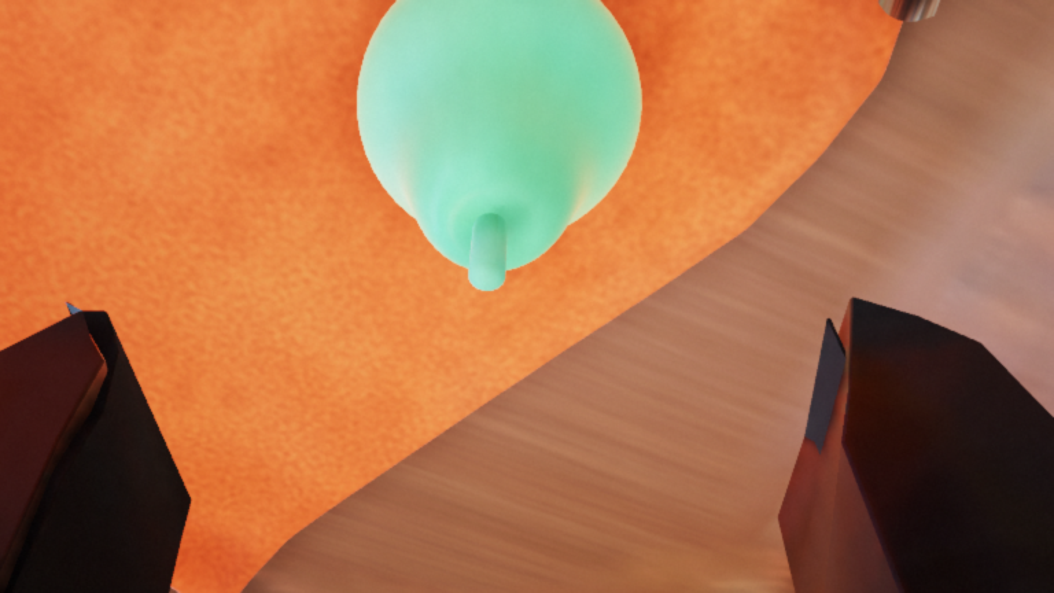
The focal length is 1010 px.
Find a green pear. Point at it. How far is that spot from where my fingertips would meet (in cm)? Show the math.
Where the fingertips would meet: at (479, 418), depth ≈ 8.5 cm
Green pear: at (452, 77), depth ≈ 12.6 cm
Ahead = object depth - fingertip depth = 12.6 - 8.5 = 4.1 cm
Right of the fingertips ≈ -0.5 cm
Down from the fingertips ≈ -3.7 cm
Total distance = √(ahead² + right² + down²) = √(4.1² + (-0.5)² + (-3.7)²) = 5.5 cm
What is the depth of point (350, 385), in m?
0.200
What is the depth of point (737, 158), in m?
0.170
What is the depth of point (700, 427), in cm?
20.9
